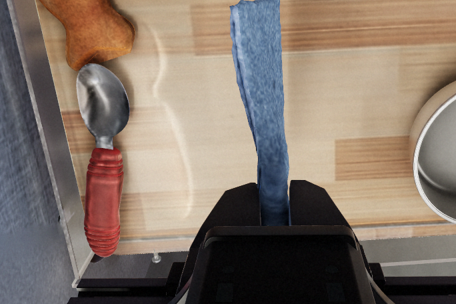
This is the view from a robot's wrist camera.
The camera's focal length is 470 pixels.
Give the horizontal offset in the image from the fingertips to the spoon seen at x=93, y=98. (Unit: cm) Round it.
left 11
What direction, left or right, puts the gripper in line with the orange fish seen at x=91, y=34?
left
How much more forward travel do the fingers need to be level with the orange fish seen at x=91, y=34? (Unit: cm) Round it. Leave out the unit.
14
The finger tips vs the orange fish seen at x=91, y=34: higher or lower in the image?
lower
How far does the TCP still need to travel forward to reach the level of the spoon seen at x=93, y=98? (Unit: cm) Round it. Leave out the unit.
15
